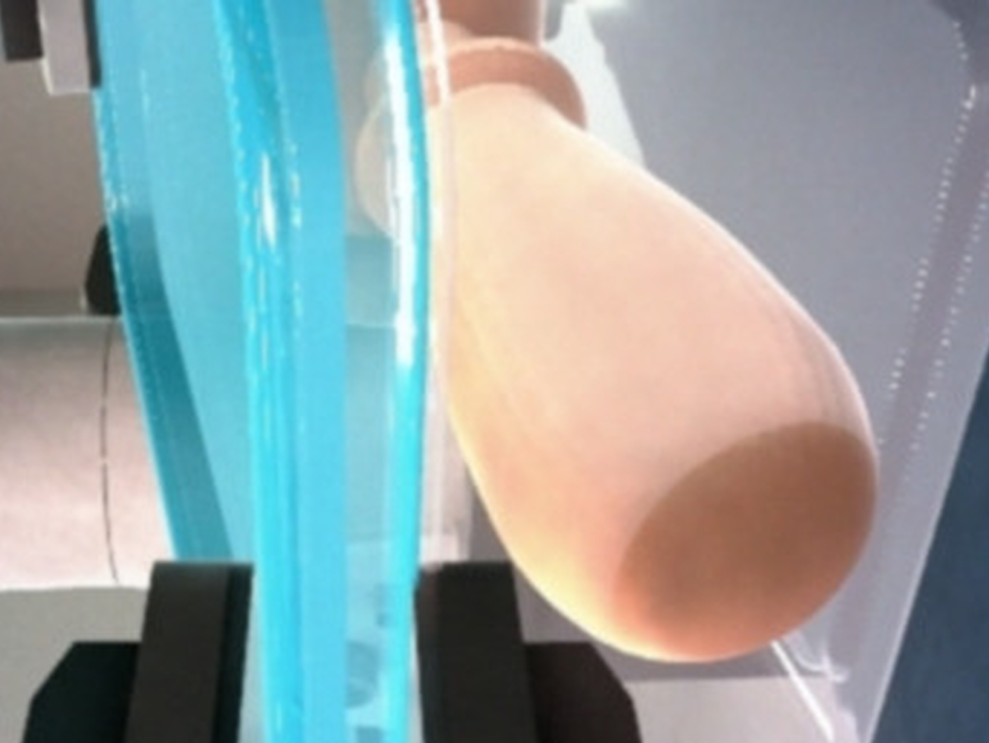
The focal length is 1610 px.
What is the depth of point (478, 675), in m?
0.097
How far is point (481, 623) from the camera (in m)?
0.100
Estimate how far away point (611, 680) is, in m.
0.102
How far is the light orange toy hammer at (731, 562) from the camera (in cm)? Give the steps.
Physical span ≈ 2.3 cm
Edges: (641, 653), (858, 436)
Apparent span = √((858 - 641)² + (653 - 436)²) = 307 px
Depth = focal length × physical span / apparent span = 1610 × 2.3 / 307 = 12.1 cm
